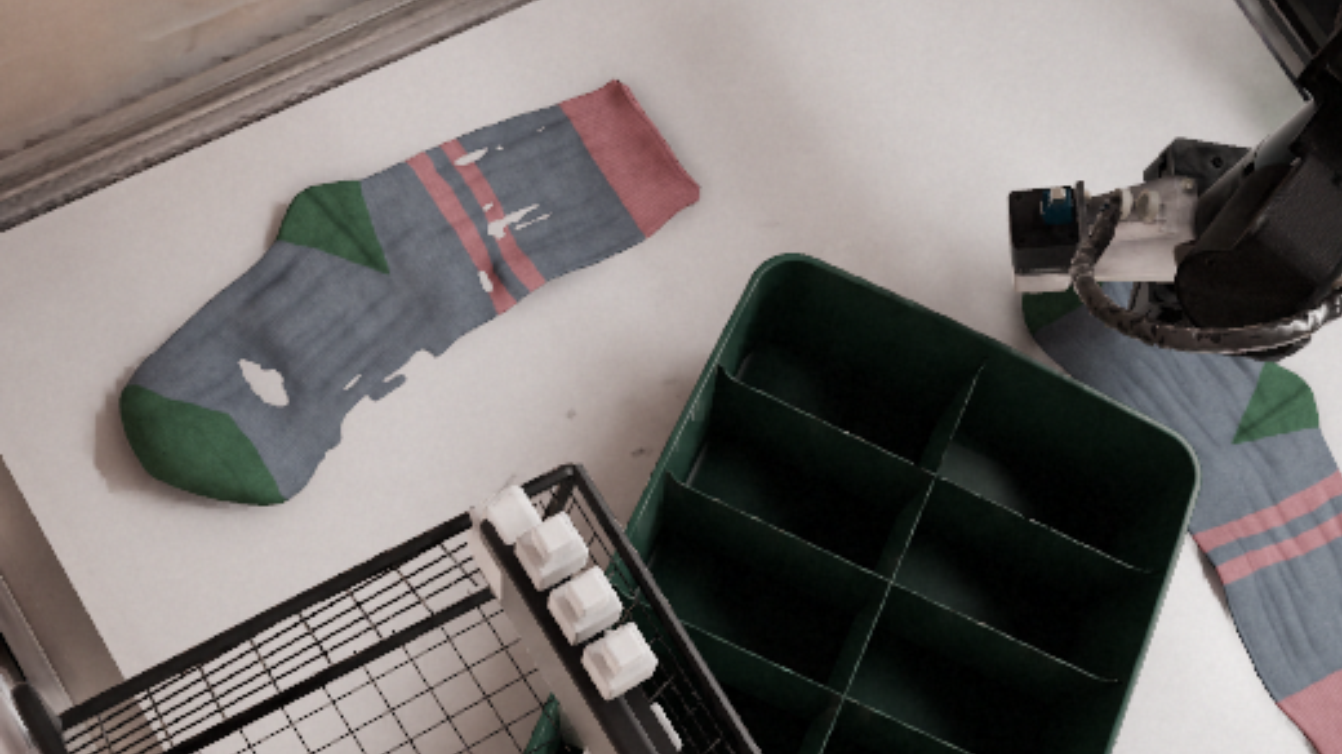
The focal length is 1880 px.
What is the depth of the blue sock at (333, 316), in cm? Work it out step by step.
Actual size ≈ 30.6 cm
Endpoints: (139, 459), (634, 98)
Apparent size = √((634 − 139)² + (459 − 98)²) = 613 px
Distance from the camera = focal length × actual size ÷ apparent size = 1880 × 30.6 ÷ 613 = 93.8 cm
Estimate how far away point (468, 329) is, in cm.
91.9
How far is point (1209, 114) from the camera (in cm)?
104.7
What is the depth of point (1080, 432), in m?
0.918
